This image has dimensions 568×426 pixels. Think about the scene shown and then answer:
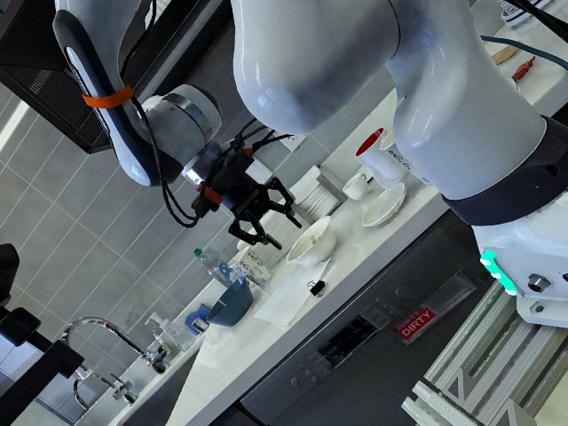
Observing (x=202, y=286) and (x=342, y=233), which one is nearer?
(x=342, y=233)

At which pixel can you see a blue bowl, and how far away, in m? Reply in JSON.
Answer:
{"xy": [233, 311], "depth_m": 1.119}

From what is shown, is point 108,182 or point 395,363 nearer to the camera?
point 395,363

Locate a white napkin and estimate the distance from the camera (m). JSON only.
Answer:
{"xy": [288, 300], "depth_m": 0.913}

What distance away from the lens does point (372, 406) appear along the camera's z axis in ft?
2.717

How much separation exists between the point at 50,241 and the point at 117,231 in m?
0.273

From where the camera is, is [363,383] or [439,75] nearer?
[439,75]

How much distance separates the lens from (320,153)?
4.228 feet

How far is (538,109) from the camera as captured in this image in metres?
0.639

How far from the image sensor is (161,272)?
1.458 meters

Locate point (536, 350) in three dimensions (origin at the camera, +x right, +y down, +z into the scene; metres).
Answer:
(0.238, 0.129, 0.365)

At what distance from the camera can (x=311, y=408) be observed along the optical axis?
2.762 feet

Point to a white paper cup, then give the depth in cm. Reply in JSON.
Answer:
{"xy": [254, 269], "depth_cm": 119.1}

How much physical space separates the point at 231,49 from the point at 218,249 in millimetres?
683

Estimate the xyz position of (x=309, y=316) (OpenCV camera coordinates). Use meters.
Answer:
(0.051, 0.208, 0.780)

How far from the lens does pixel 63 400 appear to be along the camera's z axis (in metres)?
1.671

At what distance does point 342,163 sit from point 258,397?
75.2 cm

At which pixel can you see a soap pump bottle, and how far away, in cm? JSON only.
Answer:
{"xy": [182, 343], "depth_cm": 142.9}

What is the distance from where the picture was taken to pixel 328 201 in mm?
1150

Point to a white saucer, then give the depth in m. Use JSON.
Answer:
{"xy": [390, 197], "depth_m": 0.829}

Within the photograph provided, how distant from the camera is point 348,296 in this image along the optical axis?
29.99 inches

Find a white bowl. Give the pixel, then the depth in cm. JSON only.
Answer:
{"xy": [319, 231], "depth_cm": 100.0}

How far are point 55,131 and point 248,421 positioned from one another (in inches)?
44.32
